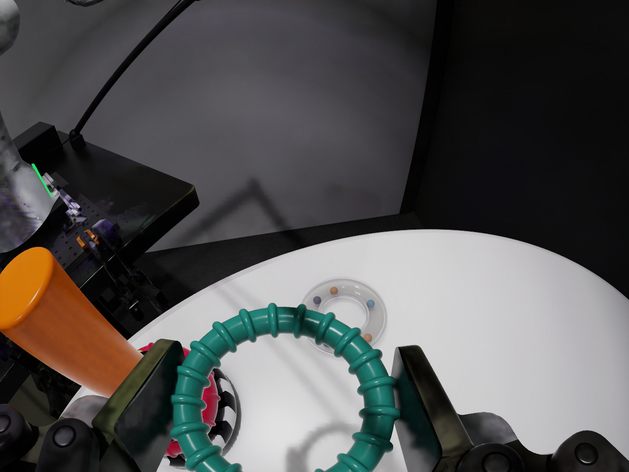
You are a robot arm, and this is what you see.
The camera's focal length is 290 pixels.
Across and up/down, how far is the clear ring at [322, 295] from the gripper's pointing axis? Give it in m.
right by 0.02 / down by 0.06
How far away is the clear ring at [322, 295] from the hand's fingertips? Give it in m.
0.19
